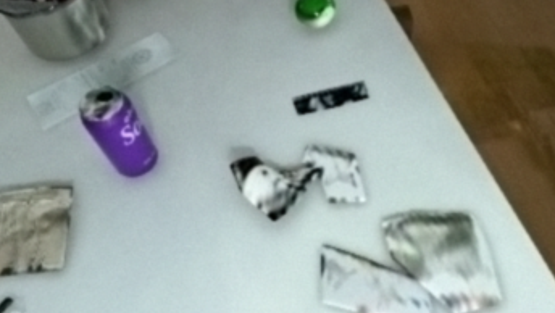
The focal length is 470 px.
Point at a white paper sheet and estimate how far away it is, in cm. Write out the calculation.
Position in the image: (134, 63)
Opposite edges: (35, 113), (171, 45)
Size in the image = sqrt((171 - 35)^2 + (113 - 45)^2) = 152 px
Real size: about 24.6 cm
Depth = focal length * real size / size in the image = 470 * 24.6 / 152 = 76.1 cm
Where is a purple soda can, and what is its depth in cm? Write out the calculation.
Position in the image: (134, 158)
Opposite edges: (93, 88), (141, 175)
Size in the image = sqrt((141 - 93)^2 + (175 - 88)^2) = 99 px
Real size: about 12.7 cm
Depth = focal length * real size / size in the image = 470 * 12.7 / 99 = 60.3 cm
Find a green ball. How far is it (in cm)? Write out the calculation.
Position in the image: (315, 13)
Opposite edges: (295, 8), (335, 8)
Size in the image = 335 - 295 = 40 px
Real size: about 6.4 cm
Depth = focal length * real size / size in the image = 470 * 6.4 / 40 = 75.2 cm
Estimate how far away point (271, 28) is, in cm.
79.7
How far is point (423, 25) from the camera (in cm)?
182.1
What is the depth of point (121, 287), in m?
0.58
